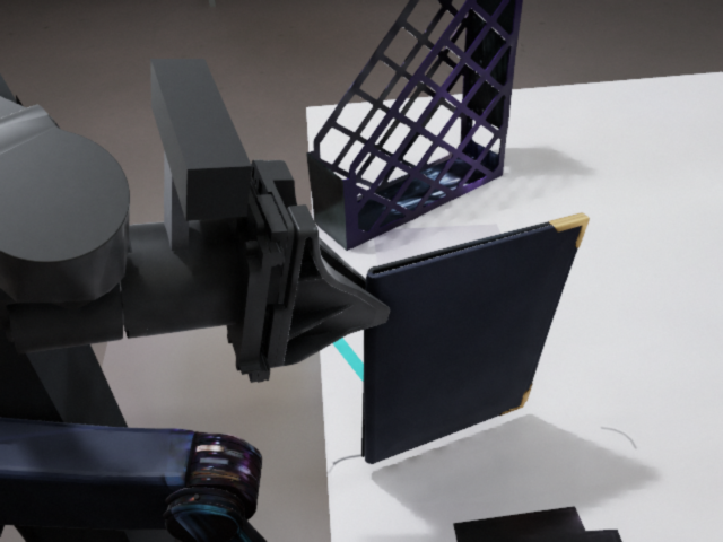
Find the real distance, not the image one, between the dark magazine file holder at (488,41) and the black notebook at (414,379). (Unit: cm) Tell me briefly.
That's roughly 48.1 cm.

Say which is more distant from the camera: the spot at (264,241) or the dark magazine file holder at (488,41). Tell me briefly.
The dark magazine file holder at (488,41) is deeper.

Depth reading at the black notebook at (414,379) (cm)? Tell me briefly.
Approximately 49.4 cm.

